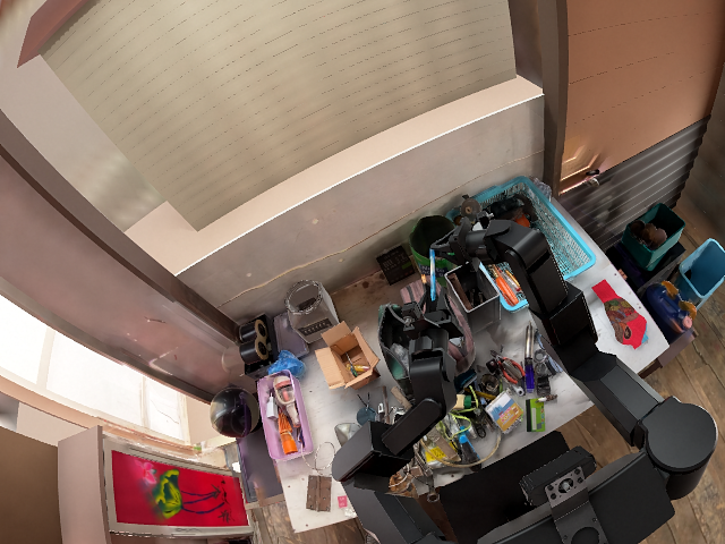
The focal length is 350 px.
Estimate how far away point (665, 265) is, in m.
1.20
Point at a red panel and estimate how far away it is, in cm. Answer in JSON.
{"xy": [184, 495], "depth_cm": 125.3}
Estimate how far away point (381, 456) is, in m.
0.59
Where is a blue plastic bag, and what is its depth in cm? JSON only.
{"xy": [289, 362], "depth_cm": 101.4}
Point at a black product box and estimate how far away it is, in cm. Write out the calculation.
Location: (391, 265)
Edge pixels: (389, 251), (403, 278)
Apparent size = √((403 - 389)² + (278 - 251)²) = 30 px
Real size ≈ 10.0 cm
Distance = focal length × real size / apparent size = 350 × 10.0 / 30 = 116.7 cm
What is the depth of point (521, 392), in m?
0.82
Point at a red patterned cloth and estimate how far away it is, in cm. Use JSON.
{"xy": [636, 330], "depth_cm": 77.6}
